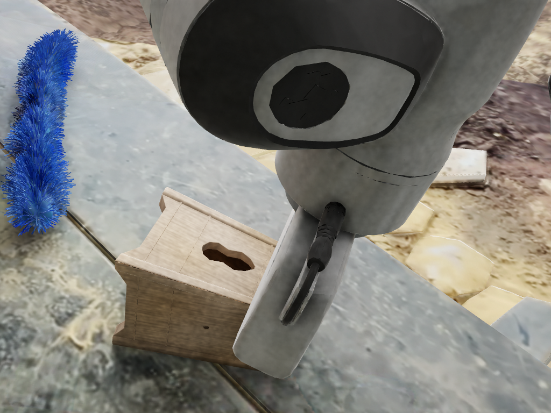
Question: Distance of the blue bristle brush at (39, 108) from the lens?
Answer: ~64.5 centimeters.

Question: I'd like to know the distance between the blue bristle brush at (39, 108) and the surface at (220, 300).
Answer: ~33.5 centimeters.

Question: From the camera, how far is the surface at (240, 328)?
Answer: ~36.5 centimeters.

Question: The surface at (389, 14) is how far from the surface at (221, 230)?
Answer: ~25.3 centimeters.

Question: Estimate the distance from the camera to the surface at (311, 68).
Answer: ~24.5 centimeters.

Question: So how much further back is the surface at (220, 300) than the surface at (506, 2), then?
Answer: ~15.7 centimeters.

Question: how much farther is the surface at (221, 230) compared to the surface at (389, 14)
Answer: ~22.1 centimeters.

